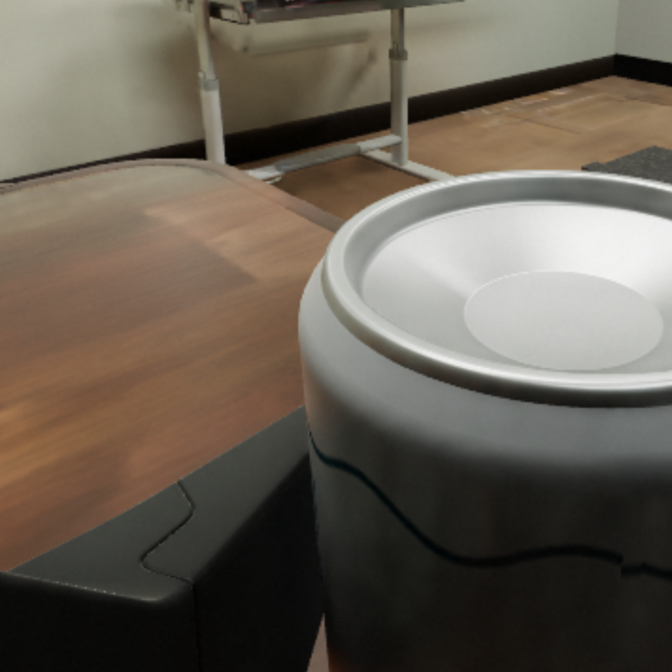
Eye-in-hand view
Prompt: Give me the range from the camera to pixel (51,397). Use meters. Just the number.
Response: 0.227

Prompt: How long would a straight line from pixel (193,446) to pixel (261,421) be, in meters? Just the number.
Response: 0.018

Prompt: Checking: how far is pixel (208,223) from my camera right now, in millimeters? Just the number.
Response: 327

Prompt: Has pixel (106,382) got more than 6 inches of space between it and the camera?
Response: yes

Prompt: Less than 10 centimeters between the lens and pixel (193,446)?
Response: no

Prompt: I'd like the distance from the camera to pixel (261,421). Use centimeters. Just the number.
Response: 21.0

